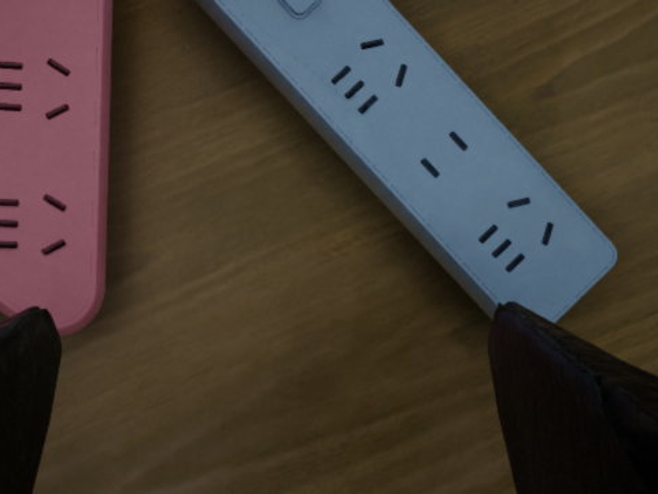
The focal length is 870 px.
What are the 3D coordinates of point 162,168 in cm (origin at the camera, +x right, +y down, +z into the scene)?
(-5.8, -2.7, 30.2)

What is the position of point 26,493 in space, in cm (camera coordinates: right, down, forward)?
(-4.6, 3.7, 13.1)

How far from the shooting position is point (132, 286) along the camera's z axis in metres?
0.300

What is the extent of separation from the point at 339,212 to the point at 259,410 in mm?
75

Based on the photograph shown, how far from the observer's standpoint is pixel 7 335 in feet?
0.392

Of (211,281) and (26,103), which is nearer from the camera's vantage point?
(26,103)

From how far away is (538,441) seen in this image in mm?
124

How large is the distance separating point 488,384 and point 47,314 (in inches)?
7.96

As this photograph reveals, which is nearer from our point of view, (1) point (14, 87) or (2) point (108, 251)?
(1) point (14, 87)

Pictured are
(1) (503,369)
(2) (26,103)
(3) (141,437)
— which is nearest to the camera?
(1) (503,369)

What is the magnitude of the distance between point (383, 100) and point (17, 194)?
11.8cm

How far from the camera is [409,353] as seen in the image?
30.8cm

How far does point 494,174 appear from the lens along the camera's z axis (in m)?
0.283

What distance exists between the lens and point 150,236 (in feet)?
0.989

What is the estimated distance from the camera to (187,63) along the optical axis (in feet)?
0.996

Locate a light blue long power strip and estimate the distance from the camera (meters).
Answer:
[444,136], 0.281 meters

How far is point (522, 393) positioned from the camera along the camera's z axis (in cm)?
13.1

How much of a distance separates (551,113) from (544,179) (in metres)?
0.041
